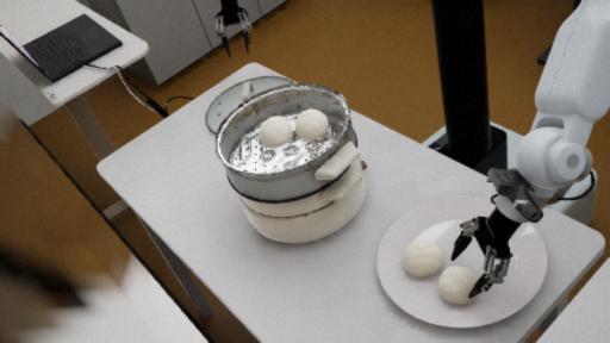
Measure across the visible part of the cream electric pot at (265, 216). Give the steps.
Physical span ~ 26.5 cm
Opposite edges: (244, 210), (364, 195)
Span in the image = sqrt((364 - 244)**2 + (210 - 195)**2) = 121 px
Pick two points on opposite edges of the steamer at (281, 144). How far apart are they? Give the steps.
Physical span ~ 28.5 cm
Opposite edges: (226, 172), (350, 110)
Span in the image = sqrt((350 - 226)**2 + (172 - 110)**2) = 139 px
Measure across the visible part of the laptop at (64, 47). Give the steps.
Physical span ~ 29.0 cm
Opposite edges: (22, 54), (121, 40)
Span in the image = sqrt((121 - 22)**2 + (54 - 40)**2) = 100 px
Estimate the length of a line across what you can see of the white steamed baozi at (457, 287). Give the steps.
Physical span ~ 6.6 cm
Opposite edges: (457, 266), (457, 303)
Span in the image = 303 - 266 = 37 px
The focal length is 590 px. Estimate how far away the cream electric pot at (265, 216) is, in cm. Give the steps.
Depth = focal length * physical span / span in the image = 590 * 26.5 / 121 = 129.2 cm
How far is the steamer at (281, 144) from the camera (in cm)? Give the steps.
Depth = focal length * physical span / span in the image = 590 * 28.5 / 139 = 121.0 cm
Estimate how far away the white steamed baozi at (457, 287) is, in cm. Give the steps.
Depth = focal length * physical span / span in the image = 590 * 6.6 / 37 = 105.2 cm
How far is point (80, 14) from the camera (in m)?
2.158
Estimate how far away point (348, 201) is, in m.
1.265
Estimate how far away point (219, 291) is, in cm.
125.6
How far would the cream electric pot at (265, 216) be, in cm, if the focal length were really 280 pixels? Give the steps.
Depth = focal length * physical span / span in the image = 280 * 26.5 / 121 = 61.3 cm
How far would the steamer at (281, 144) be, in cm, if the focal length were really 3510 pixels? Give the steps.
Depth = focal length * physical span / span in the image = 3510 * 28.5 / 139 = 719.7 cm
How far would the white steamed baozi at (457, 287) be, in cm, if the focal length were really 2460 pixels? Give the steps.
Depth = focal length * physical span / span in the image = 2460 * 6.6 / 37 = 438.8 cm
